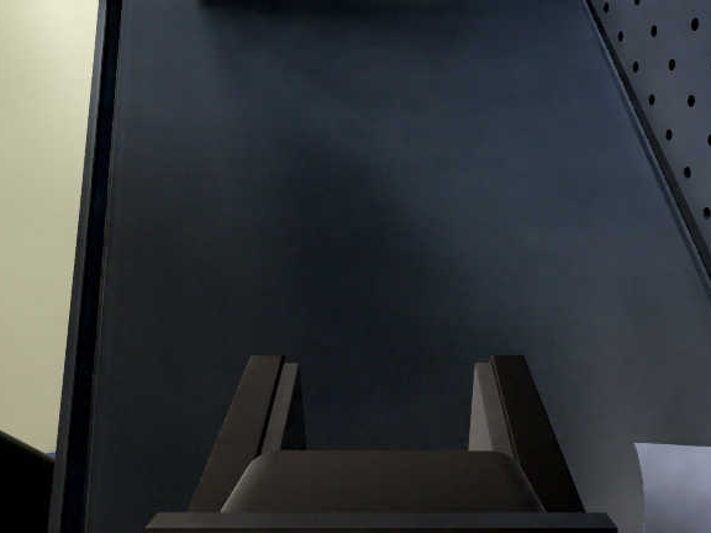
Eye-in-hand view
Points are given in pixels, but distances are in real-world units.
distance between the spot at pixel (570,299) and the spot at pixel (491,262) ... 39mm.
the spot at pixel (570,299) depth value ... 278mm.
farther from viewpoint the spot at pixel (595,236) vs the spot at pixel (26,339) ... The spot at pixel (26,339).
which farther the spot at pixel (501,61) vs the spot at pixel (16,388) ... The spot at pixel (16,388).
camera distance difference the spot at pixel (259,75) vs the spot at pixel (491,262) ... 57mm.
